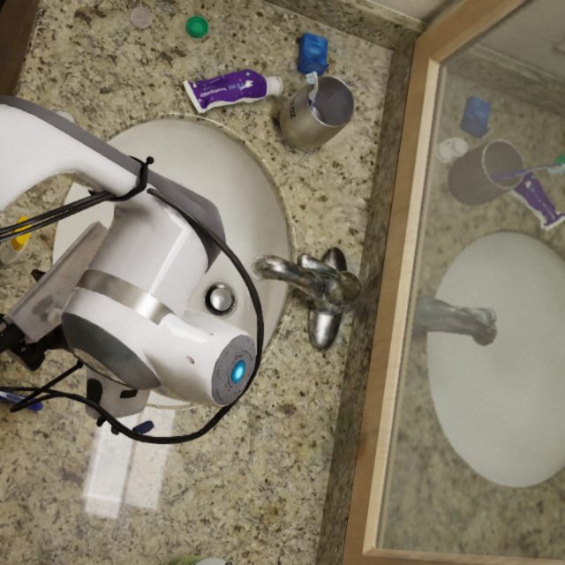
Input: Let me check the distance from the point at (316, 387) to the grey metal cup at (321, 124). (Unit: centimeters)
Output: 38 cm
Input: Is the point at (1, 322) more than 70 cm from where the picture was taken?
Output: yes
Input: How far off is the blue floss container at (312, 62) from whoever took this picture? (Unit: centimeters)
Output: 154 cm
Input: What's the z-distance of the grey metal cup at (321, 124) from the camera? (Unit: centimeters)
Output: 144 cm
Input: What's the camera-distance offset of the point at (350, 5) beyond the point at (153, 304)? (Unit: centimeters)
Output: 67 cm
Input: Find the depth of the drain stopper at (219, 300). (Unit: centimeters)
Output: 159 cm
